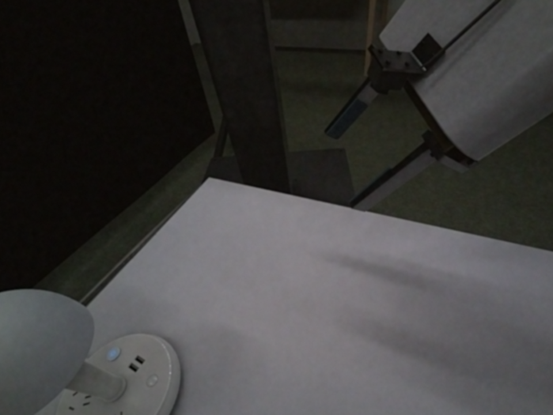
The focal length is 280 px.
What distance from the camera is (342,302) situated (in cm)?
36.2

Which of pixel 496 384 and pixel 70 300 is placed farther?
pixel 496 384

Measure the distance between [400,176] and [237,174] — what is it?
36.52 inches

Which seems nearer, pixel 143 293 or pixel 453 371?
pixel 453 371

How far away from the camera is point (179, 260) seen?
45.6 centimetres

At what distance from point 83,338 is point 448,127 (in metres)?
0.302

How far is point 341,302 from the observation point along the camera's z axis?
362 mm

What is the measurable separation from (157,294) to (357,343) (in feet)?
0.935

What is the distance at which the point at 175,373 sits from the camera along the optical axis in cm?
31.5

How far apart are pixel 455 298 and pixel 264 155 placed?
56.7 cm

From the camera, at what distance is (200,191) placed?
22.49 inches

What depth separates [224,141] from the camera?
1522 mm

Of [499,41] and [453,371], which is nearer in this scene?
[499,41]

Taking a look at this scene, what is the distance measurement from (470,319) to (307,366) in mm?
208

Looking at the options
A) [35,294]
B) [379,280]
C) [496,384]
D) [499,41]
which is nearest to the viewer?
[499,41]

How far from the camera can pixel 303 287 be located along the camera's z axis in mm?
388

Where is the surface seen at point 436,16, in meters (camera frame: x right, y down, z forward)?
(0.121, -0.144, 0.199)

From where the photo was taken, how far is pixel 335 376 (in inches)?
12.01

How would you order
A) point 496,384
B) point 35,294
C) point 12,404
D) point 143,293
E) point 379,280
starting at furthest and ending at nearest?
point 143,293 → point 379,280 → point 496,384 → point 35,294 → point 12,404

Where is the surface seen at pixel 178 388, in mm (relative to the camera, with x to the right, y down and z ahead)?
(-108, 204, 326)

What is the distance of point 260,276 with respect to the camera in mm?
411

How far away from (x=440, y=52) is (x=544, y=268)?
0.360 meters

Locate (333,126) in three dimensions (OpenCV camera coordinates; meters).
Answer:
(0.066, -0.092, 0.310)
